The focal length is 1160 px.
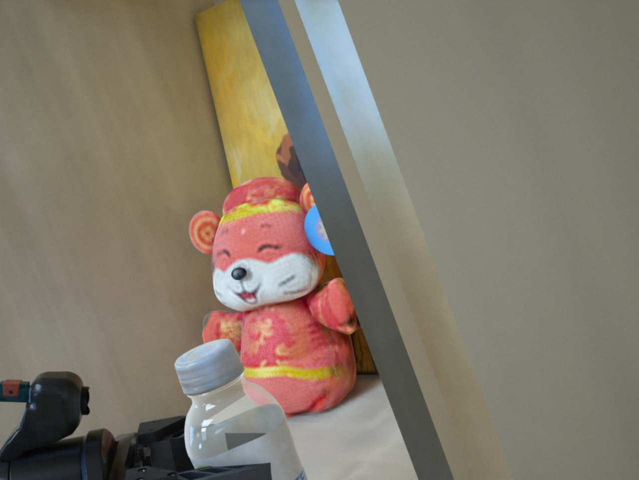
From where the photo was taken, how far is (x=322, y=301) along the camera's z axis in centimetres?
108.2

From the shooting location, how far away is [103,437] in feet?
2.400

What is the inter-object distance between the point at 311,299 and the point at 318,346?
4.5cm

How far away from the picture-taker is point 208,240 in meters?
1.158

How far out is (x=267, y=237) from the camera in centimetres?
108.9

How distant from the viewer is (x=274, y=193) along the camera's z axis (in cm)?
110.9

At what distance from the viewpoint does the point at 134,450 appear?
0.780 meters

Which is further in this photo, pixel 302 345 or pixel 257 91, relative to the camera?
pixel 257 91

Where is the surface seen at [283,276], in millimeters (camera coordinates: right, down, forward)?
(-34, 34, 1081)

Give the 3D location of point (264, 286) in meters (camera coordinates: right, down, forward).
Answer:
(-0.051, 0.044, 1.085)

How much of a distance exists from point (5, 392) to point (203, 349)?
0.124 meters

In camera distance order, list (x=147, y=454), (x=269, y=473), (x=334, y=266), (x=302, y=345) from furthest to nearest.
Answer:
(x=334, y=266) > (x=302, y=345) > (x=147, y=454) > (x=269, y=473)

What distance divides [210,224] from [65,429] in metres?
0.461

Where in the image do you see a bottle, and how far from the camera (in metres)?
[236, 433], 0.708 metres

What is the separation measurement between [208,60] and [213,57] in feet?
0.037

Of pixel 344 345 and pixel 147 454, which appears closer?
pixel 147 454

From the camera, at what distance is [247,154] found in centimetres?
123.2

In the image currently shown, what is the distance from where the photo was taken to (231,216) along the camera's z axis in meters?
1.116
